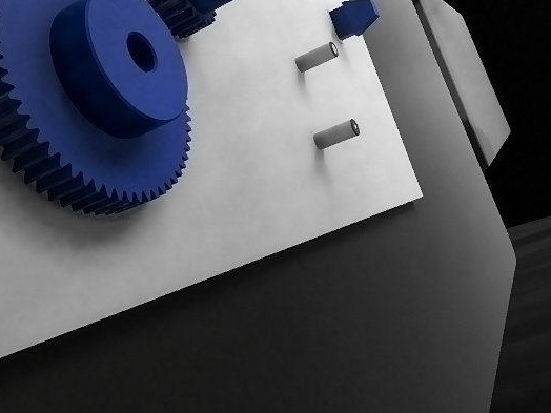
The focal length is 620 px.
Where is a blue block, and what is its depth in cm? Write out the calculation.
Location: (344, 24)
Opposite edges: (333, 25), (377, 9)
Span in the image = √((377 - 333)² + (25 - 9)²) = 47 px
Physical span ≈ 2.7 cm
Distance from the camera = focal length · physical span / span in the image = 620 · 2.7 / 47 = 35.6 cm
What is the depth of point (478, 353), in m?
0.40
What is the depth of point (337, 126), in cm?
26.5
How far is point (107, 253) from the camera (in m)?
0.13
